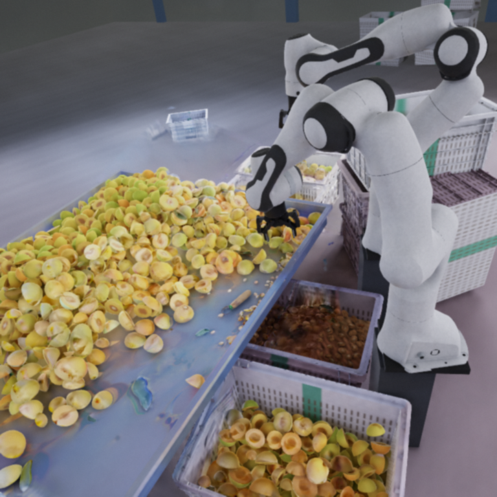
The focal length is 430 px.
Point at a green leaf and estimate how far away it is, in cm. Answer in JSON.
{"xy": [25, 478], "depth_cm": 98.6}
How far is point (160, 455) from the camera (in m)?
0.945
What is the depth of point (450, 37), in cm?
104.9
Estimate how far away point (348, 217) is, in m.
1.973
